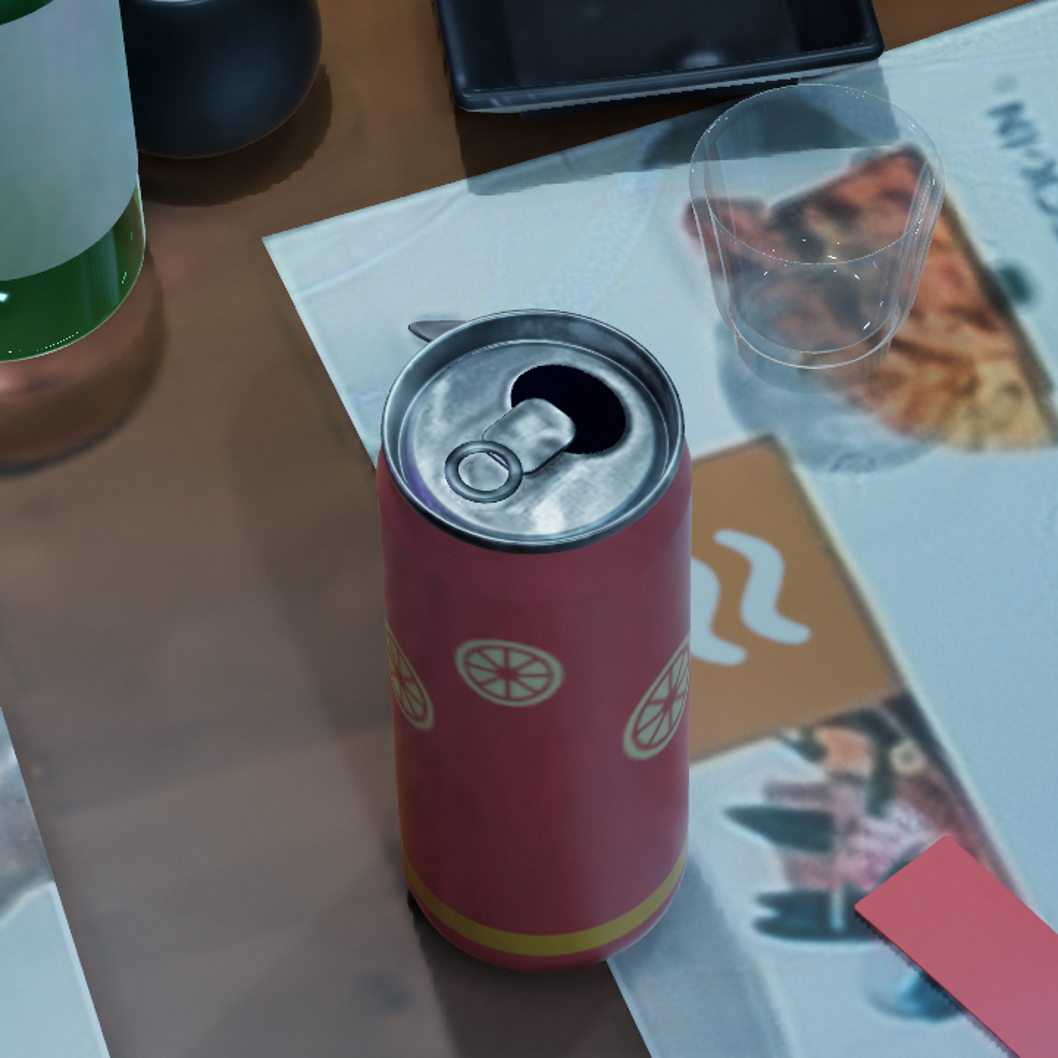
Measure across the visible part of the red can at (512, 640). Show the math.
True size ≈ 5.6 cm
Edges: (386, 640), (690, 640)
Size in the image = 690 - 386 = 304 px
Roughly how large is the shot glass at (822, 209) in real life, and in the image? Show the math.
True size ≈ 6.5 cm
Edges: (794, 85), (862, 380)
Size in the image = √((862 - 794)² + (380 - 85)²) = 303 px
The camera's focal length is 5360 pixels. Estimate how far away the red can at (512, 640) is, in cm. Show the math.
Distance = focal length · true size / size in the image = 5360 · 5.6 / 304 = 98.7 cm
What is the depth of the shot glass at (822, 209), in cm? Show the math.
Distance = focal length · true size / size in the image = 5360 · 6.5 / 303 = 115.0 cm
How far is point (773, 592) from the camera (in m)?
1.120
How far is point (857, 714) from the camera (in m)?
1.102
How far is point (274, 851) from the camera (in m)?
1.078
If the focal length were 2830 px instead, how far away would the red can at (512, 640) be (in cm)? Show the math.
Distance = focal length · true size / size in the image = 2830 · 5.6 / 304 = 52.1 cm
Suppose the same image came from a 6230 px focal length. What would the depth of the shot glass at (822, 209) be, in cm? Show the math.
Distance = focal length · true size / size in the image = 6230 · 6.5 / 303 = 133.6 cm
